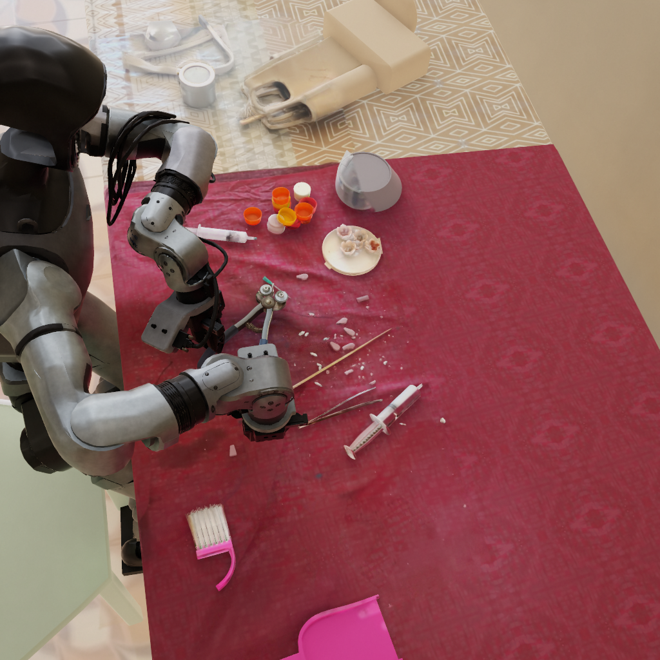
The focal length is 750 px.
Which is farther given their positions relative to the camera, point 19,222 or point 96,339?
point 96,339

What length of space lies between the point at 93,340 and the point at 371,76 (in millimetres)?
691

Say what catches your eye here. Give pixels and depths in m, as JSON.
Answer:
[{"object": "grey plastic tub", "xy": [374, 174], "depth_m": 1.251}, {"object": "large syringe", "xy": [378, 423], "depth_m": 1.041}, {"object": "brush", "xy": [210, 521], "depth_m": 0.967}, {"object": "pliers", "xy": [266, 307], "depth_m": 1.132}]

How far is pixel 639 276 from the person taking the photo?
2106mm

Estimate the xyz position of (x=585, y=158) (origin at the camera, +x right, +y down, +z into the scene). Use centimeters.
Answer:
(74.8, -50.1, 220.1)

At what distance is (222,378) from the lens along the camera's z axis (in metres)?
0.789

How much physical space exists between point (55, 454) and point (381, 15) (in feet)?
3.208

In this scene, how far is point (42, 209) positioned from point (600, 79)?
1690mm

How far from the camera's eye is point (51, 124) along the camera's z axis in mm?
744

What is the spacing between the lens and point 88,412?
28.37 inches

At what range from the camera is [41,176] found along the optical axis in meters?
0.839

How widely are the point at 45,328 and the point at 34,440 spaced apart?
1.430 ft

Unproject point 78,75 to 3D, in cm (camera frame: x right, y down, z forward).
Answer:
(-24.7, -25.0, 73.9)

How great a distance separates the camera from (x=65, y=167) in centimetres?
81.1

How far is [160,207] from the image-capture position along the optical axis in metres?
0.949

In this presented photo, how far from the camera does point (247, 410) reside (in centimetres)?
86.7

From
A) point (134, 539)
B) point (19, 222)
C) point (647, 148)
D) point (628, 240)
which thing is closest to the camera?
point (19, 222)

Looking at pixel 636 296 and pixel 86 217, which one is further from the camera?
pixel 636 296
